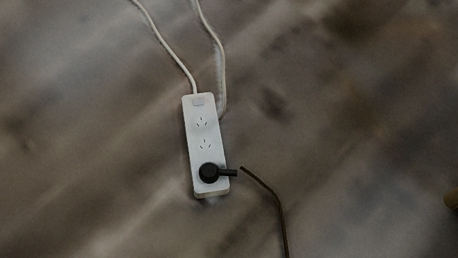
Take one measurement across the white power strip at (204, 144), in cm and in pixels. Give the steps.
Physical size: about 5.9 cm
Endpoints: (187, 147), (222, 142)
Size in pixels = sqrt((222 - 187)^2 + (147 - 142)^2) = 35 px
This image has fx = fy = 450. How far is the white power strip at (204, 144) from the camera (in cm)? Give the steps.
Distance from the camera = focal length * physical size / size in pixels = 450 * 5.9 / 35 = 75.9 cm
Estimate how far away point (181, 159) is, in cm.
77.9
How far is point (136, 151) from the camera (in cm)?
78.4
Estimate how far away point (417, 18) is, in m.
0.948
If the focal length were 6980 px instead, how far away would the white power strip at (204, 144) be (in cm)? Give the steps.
Distance from the camera = focal length * physical size / size in pixels = 6980 * 5.9 / 35 = 1176.6 cm
